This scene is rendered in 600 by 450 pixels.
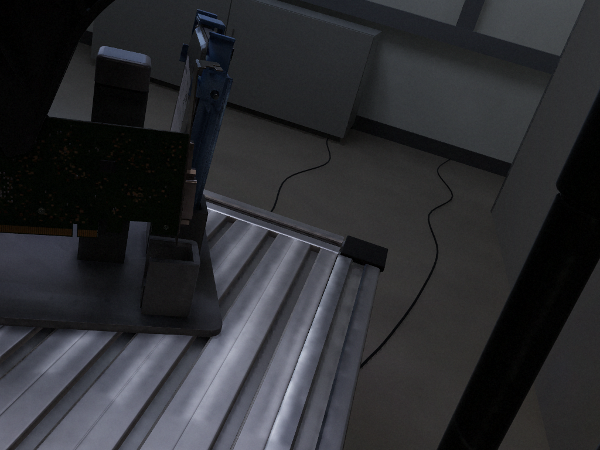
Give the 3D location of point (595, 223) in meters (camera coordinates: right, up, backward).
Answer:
(0.167, 0.001, -0.310)

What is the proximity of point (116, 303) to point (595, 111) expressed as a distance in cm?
29.9

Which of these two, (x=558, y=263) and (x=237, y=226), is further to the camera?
(x=237, y=226)

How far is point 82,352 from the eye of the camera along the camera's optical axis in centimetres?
30.1

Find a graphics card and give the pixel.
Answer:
(157, 176)

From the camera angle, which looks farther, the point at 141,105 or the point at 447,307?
the point at 447,307

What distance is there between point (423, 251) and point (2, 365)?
196.2 cm

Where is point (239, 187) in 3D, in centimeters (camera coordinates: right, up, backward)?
(-24.5, 15.2, -223.7)

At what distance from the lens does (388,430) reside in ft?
4.05

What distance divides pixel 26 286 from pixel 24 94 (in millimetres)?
121

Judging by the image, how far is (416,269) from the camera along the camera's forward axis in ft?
6.52

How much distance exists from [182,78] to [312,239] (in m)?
0.18

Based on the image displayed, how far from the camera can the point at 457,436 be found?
392 mm

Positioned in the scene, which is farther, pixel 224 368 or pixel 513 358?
pixel 513 358

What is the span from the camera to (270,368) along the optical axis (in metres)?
0.33

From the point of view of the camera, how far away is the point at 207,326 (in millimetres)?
340

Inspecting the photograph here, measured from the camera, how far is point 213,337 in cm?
34.0

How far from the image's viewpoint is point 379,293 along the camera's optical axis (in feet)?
5.79
